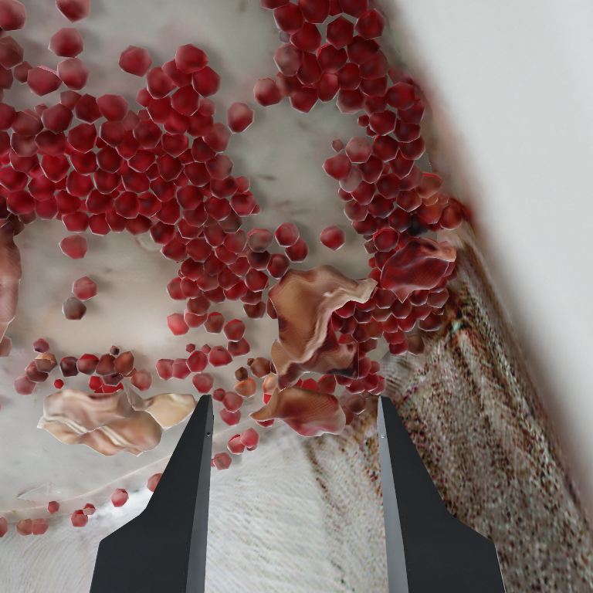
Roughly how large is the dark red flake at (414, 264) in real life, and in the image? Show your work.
Real span ≈ 1.1 cm
Edge pixels: (396, 250), (438, 283)
Apparent span = √((438 − 396)² + (283 − 250)²) = 53 px
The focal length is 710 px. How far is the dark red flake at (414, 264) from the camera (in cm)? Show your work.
Distance from the camera = focal length × real span / apparent span = 710 × 1.1 / 53 = 14.7 cm
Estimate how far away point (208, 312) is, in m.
0.146
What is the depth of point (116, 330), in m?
0.150
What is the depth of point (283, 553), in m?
0.162
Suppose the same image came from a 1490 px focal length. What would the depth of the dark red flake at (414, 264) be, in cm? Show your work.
Distance from the camera = focal length × real span / apparent span = 1490 × 1.1 / 53 = 30.9 cm
